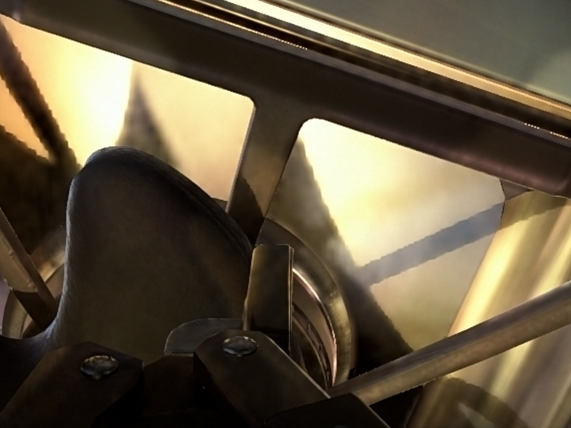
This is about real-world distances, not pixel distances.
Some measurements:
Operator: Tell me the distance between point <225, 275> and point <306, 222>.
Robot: 11.1 cm
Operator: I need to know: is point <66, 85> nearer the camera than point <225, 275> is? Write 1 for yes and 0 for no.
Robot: 0
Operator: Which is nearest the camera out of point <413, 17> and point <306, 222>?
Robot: point <413, 17>
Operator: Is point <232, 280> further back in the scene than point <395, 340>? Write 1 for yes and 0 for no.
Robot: 0
